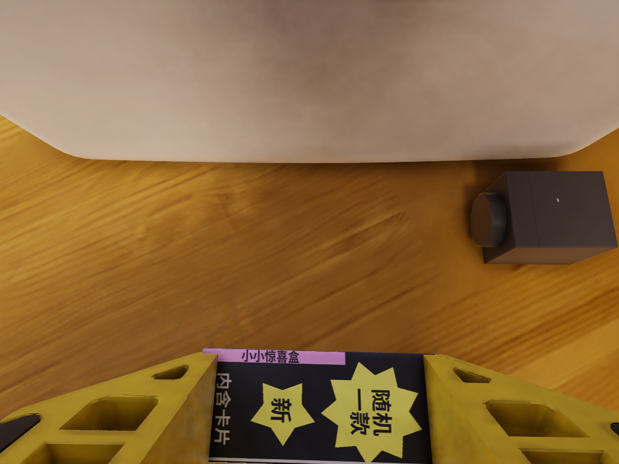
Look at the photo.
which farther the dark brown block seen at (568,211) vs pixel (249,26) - the dark brown block seen at (568,211)
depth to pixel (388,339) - 7.0 inches
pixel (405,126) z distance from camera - 6.0 inches
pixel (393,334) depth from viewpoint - 7.0 inches
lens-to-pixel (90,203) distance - 7.7 inches
